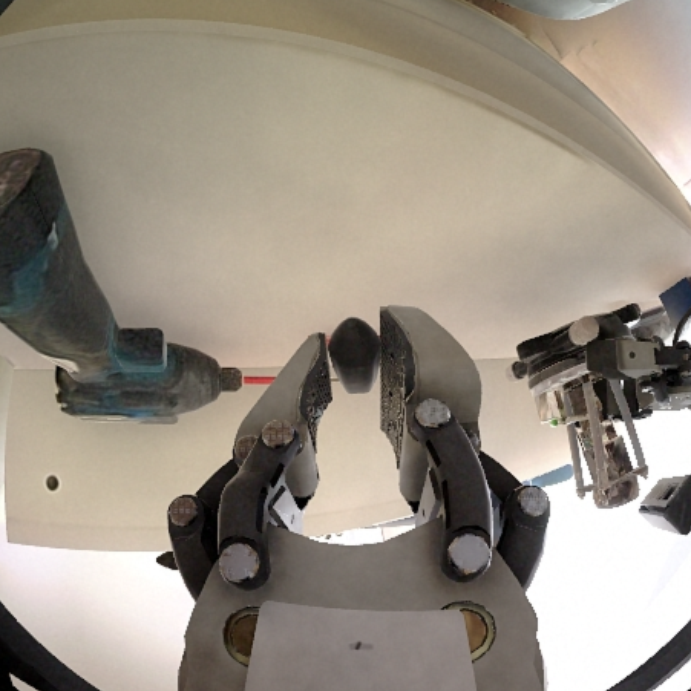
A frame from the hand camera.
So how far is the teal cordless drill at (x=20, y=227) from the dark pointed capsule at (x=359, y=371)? The distance from the teal cordless drill at (x=20, y=227) to the dark pointed capsule at (x=359, y=371) is 5.0 inches.
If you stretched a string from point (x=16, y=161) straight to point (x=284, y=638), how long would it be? The straight-line distance between point (x=16, y=161) and point (x=284, y=638) is 6.2 inches.
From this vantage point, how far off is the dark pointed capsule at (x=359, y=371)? In camera coordinates, the dark pointed capsule at (x=359, y=371) has a depth of 5.1 inches.
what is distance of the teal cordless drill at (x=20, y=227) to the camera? In camera coordinates, the teal cordless drill at (x=20, y=227) has a depth of 3.2 inches.
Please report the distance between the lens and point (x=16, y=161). Measured from the camera, point (x=16, y=161) is 3.1 inches away.
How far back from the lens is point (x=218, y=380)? The distance between the lens and point (x=218, y=380) is 9.4 inches.
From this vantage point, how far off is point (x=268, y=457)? The camera depth at point (x=268, y=457) is 3.2 inches.
